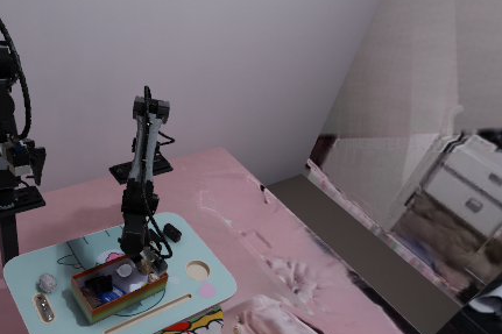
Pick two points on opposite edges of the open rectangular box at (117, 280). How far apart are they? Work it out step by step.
Real size ≈ 14.3 cm
Opposite edges: (108, 260), (130, 305)
Size in the image = √((130 - 108)² + (305 - 260)²) = 50 px
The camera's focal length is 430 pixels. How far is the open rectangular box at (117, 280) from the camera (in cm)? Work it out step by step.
Distance from the camera = focal length · real size / size in the image = 430 · 14.3 / 50 = 123.0 cm
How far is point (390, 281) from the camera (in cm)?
248.4
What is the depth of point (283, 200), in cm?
284.7
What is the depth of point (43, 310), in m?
1.147
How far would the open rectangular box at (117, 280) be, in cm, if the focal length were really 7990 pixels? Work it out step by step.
Distance from the camera = focal length · real size / size in the image = 7990 · 14.3 / 50 = 2285.1 cm
